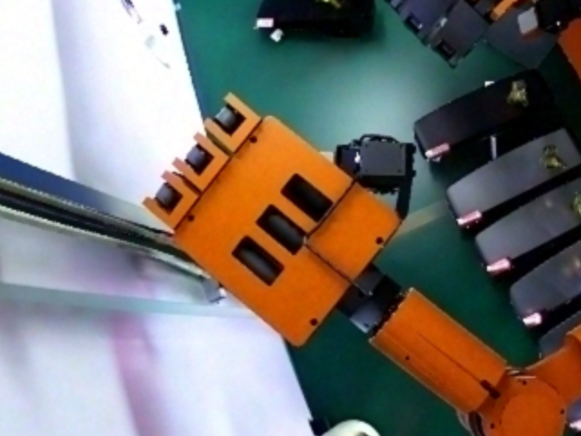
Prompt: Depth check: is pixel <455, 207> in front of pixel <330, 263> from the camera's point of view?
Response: nope

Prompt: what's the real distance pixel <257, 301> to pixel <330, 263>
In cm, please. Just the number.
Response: 5.9

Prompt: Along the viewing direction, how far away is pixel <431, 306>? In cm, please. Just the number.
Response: 38.4

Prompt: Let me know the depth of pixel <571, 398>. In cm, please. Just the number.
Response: 40.1

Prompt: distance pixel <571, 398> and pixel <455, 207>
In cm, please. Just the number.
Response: 34.7

